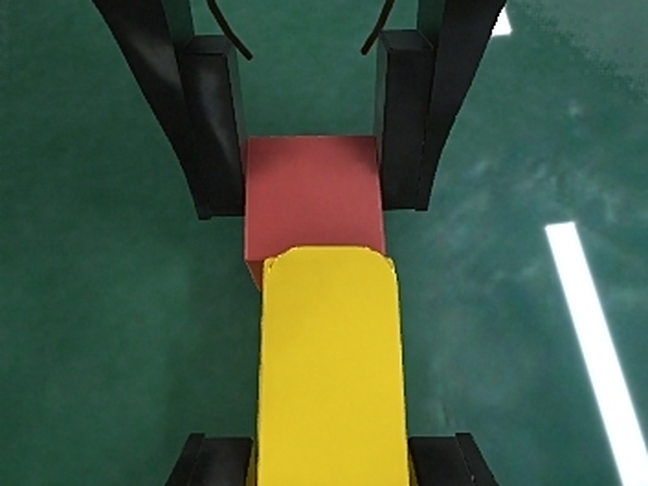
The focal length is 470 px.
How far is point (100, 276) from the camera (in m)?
0.151
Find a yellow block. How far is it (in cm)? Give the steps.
Position in the image: (335, 419)
Endpoints: (259, 412), (405, 412)
Span in the image = 405 - 259 = 146 px
Actual span ≈ 2.7 cm
Depth = focal length × actual span / span in the image = 470 × 2.7 / 146 = 8.7 cm
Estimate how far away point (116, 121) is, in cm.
17.0
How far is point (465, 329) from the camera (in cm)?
14.7
